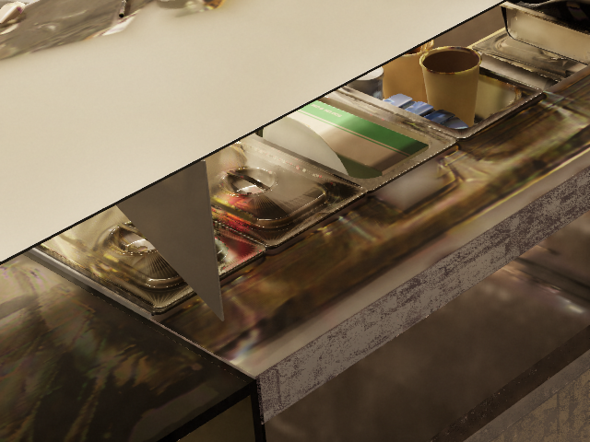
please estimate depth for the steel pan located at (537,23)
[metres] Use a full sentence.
The steel pan located at (537,23) lies at roughly 2.5 m from the camera.
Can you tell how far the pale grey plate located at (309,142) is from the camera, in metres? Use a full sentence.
The pale grey plate located at (309,142) is at a depth of 2.1 m.
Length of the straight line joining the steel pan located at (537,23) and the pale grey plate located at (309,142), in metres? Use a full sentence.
The distance separating the steel pan located at (537,23) and the pale grey plate located at (309,142) is roughly 0.5 m.
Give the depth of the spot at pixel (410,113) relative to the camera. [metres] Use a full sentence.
The spot at pixel (410,113) appears at a camera distance of 2.3 m.
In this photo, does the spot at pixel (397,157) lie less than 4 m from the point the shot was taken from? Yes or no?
yes
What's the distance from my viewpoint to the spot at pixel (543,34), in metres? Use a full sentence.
From where the picture was taken, the spot at pixel (543,34) is about 2.5 m away.
